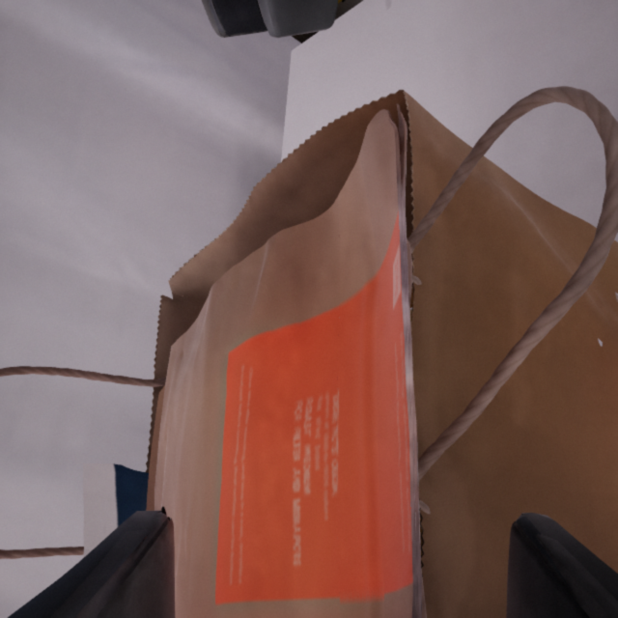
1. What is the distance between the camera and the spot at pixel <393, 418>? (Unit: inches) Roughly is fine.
5 in
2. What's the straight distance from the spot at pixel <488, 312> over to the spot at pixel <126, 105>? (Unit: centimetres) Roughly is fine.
62 cm
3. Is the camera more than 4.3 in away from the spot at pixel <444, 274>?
yes
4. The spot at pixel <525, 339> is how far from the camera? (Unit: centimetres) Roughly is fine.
14 cm
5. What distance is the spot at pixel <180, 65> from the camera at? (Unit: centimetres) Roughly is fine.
81 cm
